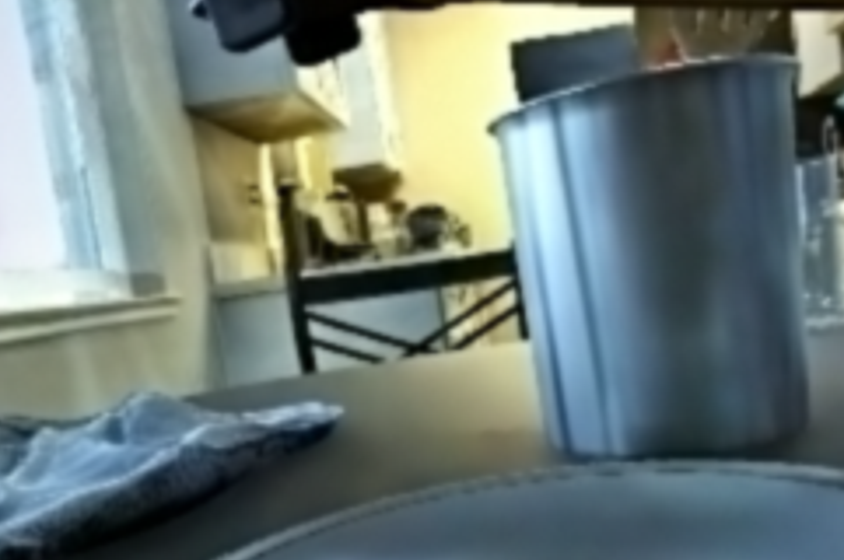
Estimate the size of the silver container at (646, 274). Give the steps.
Physical span: about 16.2 cm
Edges: (639, 70), (703, 454)
Apparent span = sqrt((703 - 639)^2 + (454 - 70)^2) = 389 px
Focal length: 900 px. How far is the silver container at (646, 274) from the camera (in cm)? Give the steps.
Distance from the camera = focal length * physical span / apparent span = 900 * 16.2 / 389 = 37.5 cm
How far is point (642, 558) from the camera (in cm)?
24.6
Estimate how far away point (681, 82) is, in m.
0.36
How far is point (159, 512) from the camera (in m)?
0.39
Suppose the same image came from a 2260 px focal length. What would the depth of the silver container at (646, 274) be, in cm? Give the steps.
Distance from the camera = focal length * physical span / apparent span = 2260 * 16.2 / 389 = 94.1 cm
